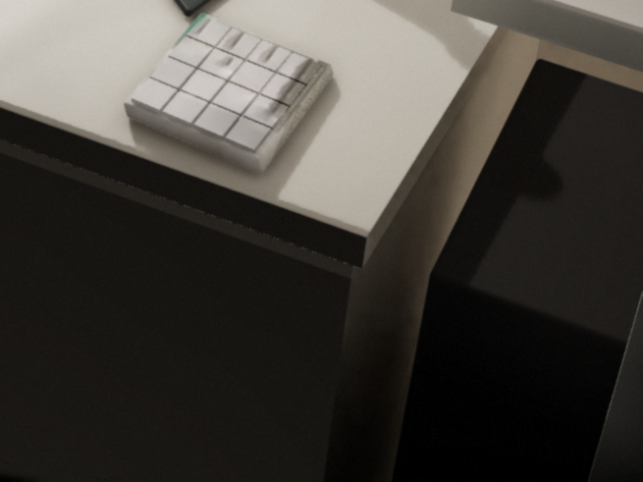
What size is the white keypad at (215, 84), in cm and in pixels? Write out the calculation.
Actual size: about 9.7 cm
Edge pixels: (159, 60), (299, 121)
Size in pixels = sqrt((299 - 159)^2 + (121 - 60)^2) = 153 px
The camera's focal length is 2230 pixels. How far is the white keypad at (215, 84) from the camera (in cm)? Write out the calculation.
Distance = focal length * actual size / size in pixels = 2230 * 9.7 / 153 = 141.4 cm
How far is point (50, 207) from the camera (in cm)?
144.4
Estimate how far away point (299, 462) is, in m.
1.521
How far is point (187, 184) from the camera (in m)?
1.374
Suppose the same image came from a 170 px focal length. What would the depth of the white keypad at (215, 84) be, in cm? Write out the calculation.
Distance = focal length * actual size / size in pixels = 170 * 9.7 / 153 = 10.8 cm
